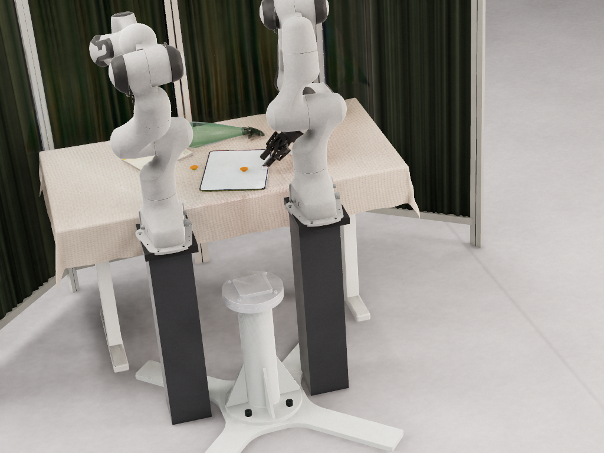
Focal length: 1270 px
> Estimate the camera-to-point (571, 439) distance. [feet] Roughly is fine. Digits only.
14
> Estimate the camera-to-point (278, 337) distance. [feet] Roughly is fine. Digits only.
16
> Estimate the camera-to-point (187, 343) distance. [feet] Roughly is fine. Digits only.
14
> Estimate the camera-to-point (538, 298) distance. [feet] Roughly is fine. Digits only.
16
